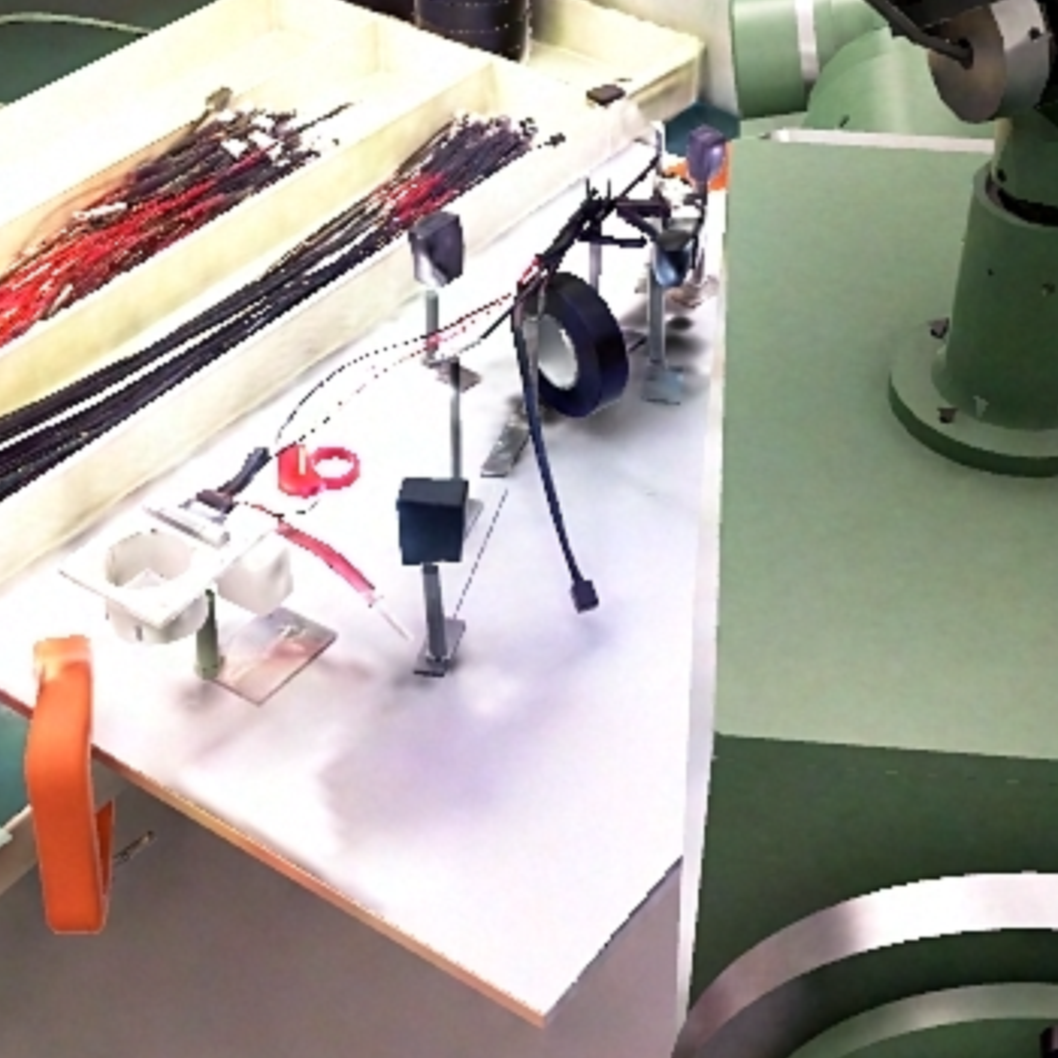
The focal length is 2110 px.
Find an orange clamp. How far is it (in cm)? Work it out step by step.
Pixel: (64, 820)
Edge pixels: (65, 634), (106, 912)
Size in the image = √((106 − 65)² + (912 − 634)²) = 281 px
True size ≈ 13.0 cm
Depth = focal length × true size / size in the image = 2110 × 13.0 / 281 = 97.6 cm
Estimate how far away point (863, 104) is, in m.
0.823
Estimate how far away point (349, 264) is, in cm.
124.6
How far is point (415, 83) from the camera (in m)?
1.453
